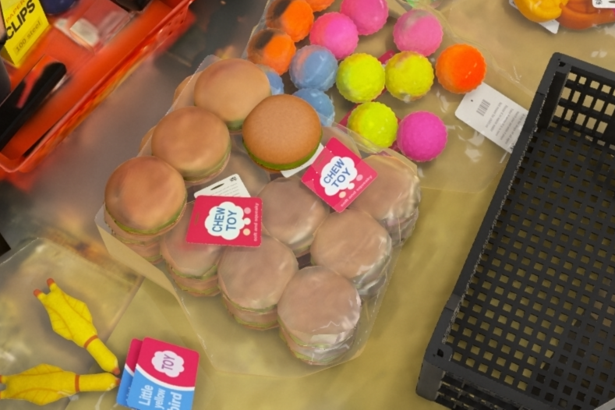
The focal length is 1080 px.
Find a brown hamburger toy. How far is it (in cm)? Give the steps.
Pixel: (295, 133)
Edges: (253, 162), (310, 105)
Size in the image = √((310 − 253)² + (162 − 105)²) = 81 px
Physical size ≈ 9.0 cm
Depth = focal length × physical size / size in the image = 1080 × 9.0 / 81 = 120.0 cm
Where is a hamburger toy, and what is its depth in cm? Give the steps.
Pixel: (143, 206)
Edges: (116, 168), (174, 225)
Size in the image = √((174 − 116)² + (225 − 168)²) = 81 px
Physical size ≈ 8.9 cm
Depth = focal length × physical size / size in the image = 1080 × 8.9 / 81 = 118.7 cm
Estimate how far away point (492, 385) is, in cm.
103.3
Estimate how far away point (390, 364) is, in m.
1.186
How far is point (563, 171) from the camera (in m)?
1.277
